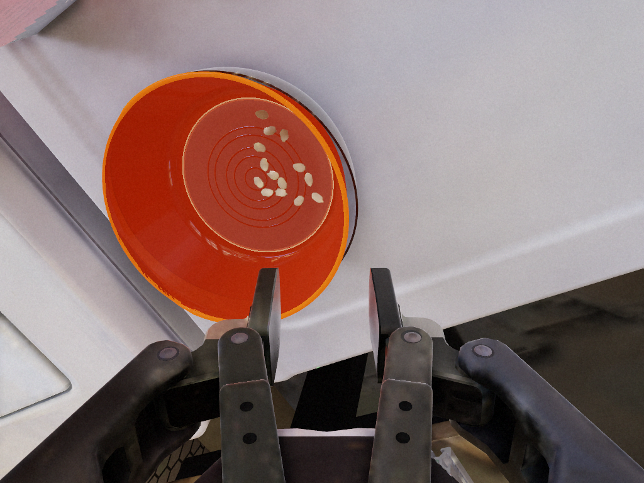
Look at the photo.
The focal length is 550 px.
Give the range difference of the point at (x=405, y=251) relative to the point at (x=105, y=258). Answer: -10.2cm
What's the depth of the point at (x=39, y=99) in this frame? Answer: 31.2cm
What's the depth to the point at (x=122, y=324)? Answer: 41.8cm
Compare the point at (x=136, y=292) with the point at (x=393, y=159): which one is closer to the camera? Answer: the point at (x=393, y=159)
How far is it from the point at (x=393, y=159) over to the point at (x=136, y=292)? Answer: 25.1cm
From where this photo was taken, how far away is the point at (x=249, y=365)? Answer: 14.1cm
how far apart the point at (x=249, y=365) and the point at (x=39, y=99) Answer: 24.8cm
